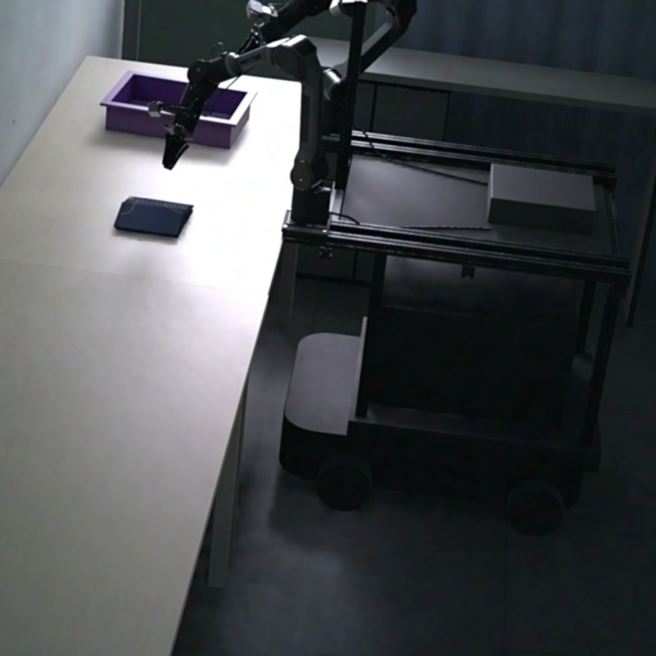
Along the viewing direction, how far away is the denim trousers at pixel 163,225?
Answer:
14 ft, roughly.
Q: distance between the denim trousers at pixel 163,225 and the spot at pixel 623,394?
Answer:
Approximately 6 ft.
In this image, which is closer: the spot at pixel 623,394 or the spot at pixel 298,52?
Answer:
The spot at pixel 298,52 is closest.
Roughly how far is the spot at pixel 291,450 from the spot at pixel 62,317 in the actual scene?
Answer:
It comes to 3 ft.
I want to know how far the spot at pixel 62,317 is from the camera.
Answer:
13 ft, roughly.
